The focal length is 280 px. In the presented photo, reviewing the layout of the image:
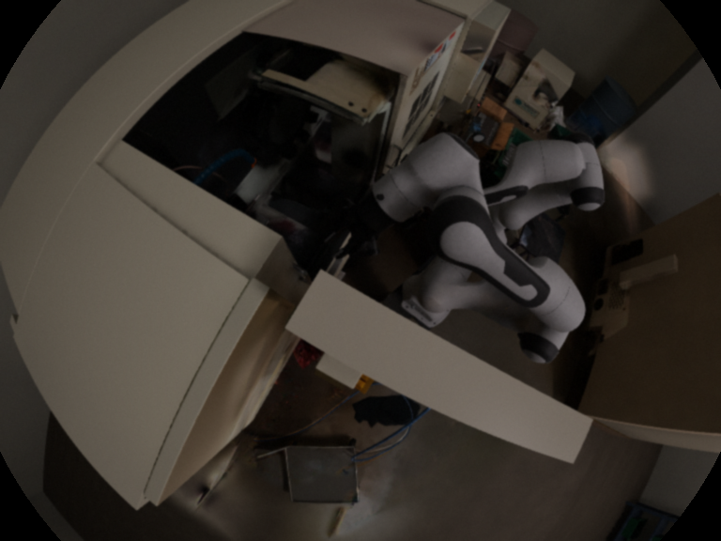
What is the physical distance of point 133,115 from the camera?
0.469m

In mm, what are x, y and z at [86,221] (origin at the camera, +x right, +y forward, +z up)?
(-595, 388, 107)

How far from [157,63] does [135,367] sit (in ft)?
2.776

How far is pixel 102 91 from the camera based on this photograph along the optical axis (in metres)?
0.485

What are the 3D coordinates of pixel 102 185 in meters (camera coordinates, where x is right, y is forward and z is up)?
(-0.575, 0.410, 0.190)

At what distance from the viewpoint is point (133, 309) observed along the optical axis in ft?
1.187

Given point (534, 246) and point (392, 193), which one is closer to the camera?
point (392, 193)

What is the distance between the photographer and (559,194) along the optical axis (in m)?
0.672

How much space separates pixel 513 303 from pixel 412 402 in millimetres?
1290

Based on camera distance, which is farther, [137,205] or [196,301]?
[137,205]

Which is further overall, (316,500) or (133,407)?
(316,500)

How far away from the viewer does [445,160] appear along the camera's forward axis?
0.386 meters

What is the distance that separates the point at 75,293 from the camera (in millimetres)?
352

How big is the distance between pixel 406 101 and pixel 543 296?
2.087 ft

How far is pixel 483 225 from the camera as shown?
34.8cm

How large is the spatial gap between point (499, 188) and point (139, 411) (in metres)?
0.875

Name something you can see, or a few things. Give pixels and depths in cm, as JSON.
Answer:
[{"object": "dark cloth", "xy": [374, 410], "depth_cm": 162.6}, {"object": "green crate", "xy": [519, 136], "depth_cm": 124.1}]

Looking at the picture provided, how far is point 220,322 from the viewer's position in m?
0.373
